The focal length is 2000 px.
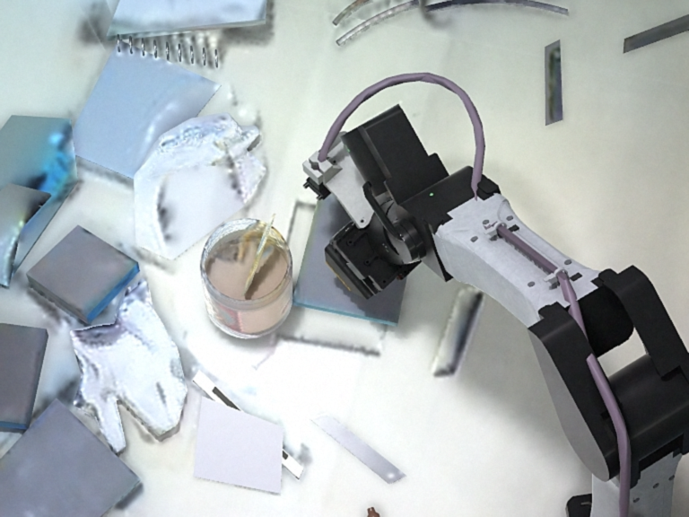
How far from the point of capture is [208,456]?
1789 mm

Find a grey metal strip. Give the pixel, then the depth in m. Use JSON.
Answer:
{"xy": [378, 465], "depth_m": 1.791}

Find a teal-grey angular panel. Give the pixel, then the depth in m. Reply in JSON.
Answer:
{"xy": [45, 140], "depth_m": 1.887}

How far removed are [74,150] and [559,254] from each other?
60.0cm

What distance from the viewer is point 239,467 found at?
178.6cm

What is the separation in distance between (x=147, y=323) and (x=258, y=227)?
140mm

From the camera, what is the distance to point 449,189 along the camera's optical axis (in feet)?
5.160

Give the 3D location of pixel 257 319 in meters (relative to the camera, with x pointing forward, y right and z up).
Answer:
(1.778, -0.078, -0.054)

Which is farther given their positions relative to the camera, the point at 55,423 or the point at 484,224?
the point at 55,423

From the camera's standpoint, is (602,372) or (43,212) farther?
(43,212)

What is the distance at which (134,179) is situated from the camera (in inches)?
73.96

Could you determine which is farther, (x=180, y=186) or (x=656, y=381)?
(x=180, y=186)

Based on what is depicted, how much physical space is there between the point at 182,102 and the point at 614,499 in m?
0.632

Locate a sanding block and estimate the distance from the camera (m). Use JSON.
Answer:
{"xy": [82, 260], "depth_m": 1.828}

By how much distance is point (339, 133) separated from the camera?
5.781ft

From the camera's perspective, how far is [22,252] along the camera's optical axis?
185.0 centimetres

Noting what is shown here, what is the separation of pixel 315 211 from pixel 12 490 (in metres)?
0.377

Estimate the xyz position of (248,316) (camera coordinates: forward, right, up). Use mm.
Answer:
(1767, -84, -51)

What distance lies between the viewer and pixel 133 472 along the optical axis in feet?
5.843

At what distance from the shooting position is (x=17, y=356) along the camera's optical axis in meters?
1.800
